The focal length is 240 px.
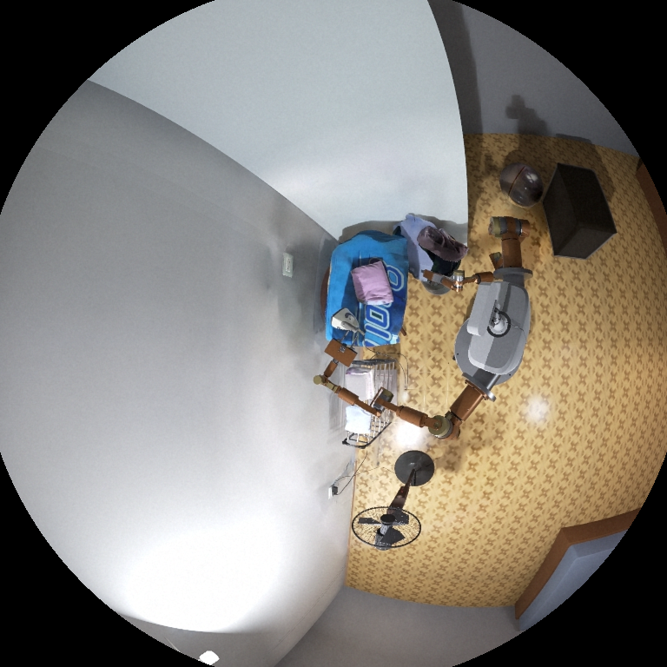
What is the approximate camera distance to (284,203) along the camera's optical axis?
4.075ft

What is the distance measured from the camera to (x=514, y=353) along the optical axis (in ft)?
2.078

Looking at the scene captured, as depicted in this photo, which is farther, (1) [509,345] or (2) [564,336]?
(2) [564,336]

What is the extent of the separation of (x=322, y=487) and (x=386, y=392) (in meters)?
1.078

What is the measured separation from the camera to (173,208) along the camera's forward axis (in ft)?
2.197

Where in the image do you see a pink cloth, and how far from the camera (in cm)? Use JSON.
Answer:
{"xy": [368, 291], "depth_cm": 132.4}

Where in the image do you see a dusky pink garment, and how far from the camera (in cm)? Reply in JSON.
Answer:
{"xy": [452, 247], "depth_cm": 133.4}

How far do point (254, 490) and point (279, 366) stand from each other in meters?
0.672

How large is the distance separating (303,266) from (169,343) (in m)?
0.948

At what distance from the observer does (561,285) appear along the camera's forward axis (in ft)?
4.815

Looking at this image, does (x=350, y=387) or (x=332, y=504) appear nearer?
(x=350, y=387)

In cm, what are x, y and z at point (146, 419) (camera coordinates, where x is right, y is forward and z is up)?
(-61.3, 60.0, -28.3)

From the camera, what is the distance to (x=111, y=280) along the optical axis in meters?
0.504

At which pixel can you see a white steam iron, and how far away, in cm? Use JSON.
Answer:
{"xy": [338, 321], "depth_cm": 118.5}

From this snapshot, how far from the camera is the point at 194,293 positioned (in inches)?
31.28

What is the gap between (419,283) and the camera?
6.902 feet

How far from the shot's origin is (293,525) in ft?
4.182

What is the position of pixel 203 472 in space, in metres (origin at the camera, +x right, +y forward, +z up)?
(-0.523, 0.776, -0.558)

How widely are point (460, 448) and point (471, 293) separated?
1.374 m

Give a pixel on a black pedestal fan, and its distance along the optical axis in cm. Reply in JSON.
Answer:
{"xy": [421, 466], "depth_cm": 189.4}

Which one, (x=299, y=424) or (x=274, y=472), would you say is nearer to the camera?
(x=274, y=472)
